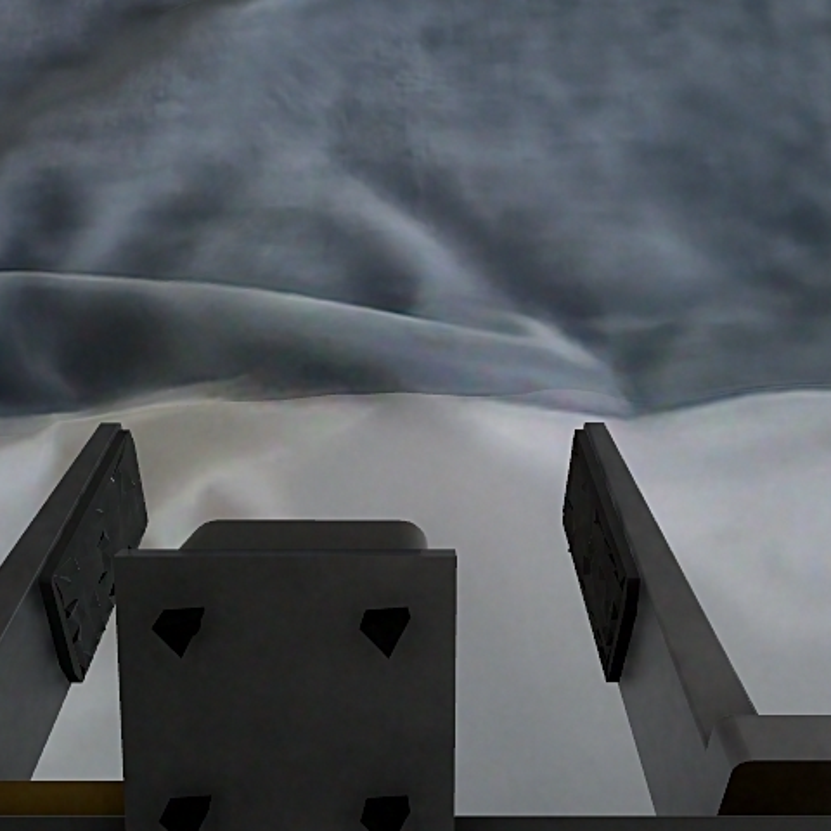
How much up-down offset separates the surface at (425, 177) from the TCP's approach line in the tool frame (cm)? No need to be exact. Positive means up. 2
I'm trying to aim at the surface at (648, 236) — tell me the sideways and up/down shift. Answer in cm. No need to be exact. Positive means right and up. [10, 0]
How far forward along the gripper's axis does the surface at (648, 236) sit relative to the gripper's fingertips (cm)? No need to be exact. 14
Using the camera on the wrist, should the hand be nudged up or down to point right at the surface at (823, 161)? up
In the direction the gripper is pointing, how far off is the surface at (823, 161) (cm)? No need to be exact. 15
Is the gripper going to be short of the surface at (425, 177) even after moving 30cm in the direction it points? No.
